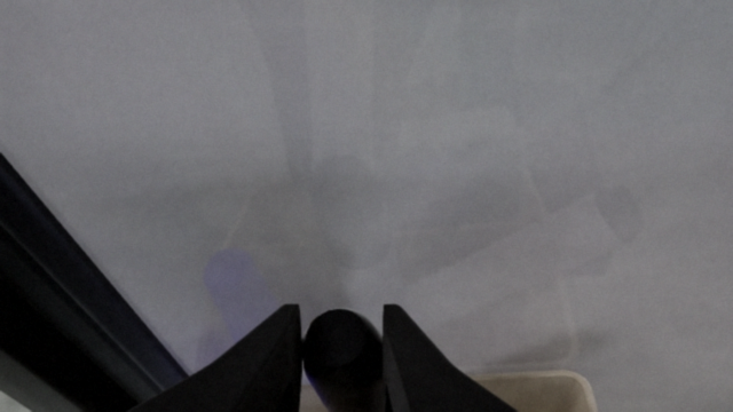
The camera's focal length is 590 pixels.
> how far away is the surface at 278,410 from the camera in this shot
Report lengths in centimeters.
Roughly 9.8 cm from the viewpoint.
> Tell me the depth offset from the surface at 0,151 to the surface at 653,379. Report lengths in centimeters.
Estimated 8.2 cm.
> Going by depth from the camera, is the surface at 343,399 the nearer one relative to the surface at 312,89?
nope
> Would the surface at 506,163 be more than 6 cm from the camera in this shot?
yep
> How far from the camera would you say the surface at 698,369 is, in centimeters?
It's about 17.5 cm away.
> Distance from the surface at 506,163 to the surface at 343,399, in centimeters?
I'd say 5.4 cm.
